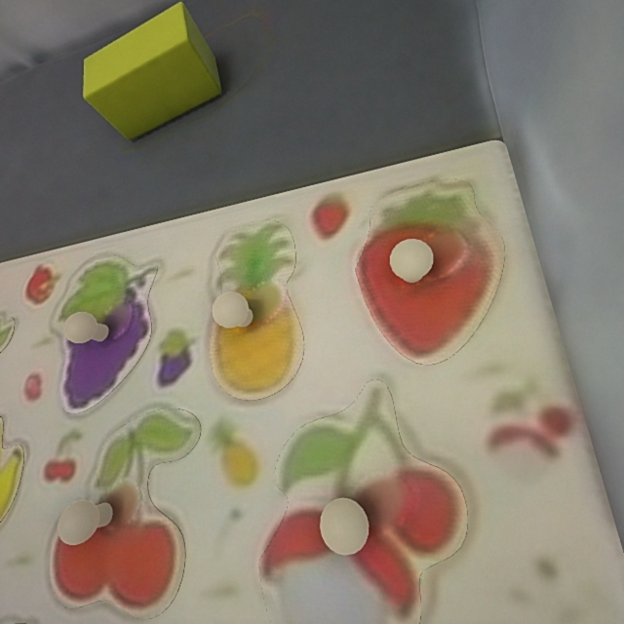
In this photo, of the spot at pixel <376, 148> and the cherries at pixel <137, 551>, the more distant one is the spot at pixel <376, 148>.
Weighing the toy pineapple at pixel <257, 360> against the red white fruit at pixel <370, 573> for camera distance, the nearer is the red white fruit.
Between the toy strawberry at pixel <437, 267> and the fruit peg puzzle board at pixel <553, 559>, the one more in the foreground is the fruit peg puzzle board.
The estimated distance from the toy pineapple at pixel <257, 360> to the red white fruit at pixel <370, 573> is 6.8 centimetres.
